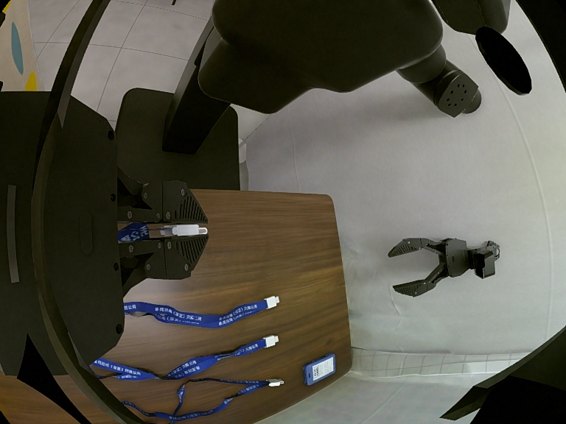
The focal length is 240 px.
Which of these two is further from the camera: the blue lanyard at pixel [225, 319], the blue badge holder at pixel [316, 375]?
The farther one is the blue badge holder.
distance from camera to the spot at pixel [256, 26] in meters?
Depth: 0.201 m.
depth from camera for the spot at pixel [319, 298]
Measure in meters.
It's roughly 0.635 m from the lens.
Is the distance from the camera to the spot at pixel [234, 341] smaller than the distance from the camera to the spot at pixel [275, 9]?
No
